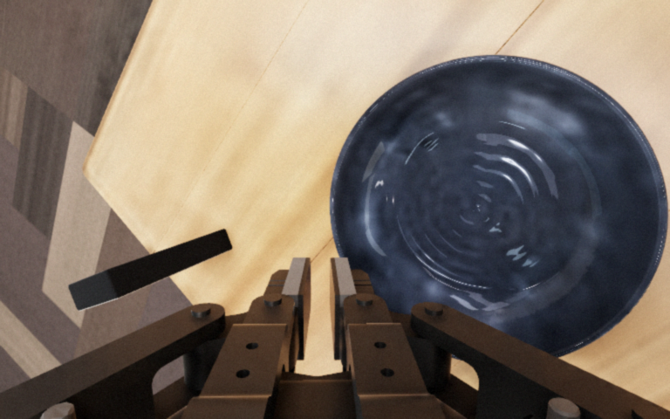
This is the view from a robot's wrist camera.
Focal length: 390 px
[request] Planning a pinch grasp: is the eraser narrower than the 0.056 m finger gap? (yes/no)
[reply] yes
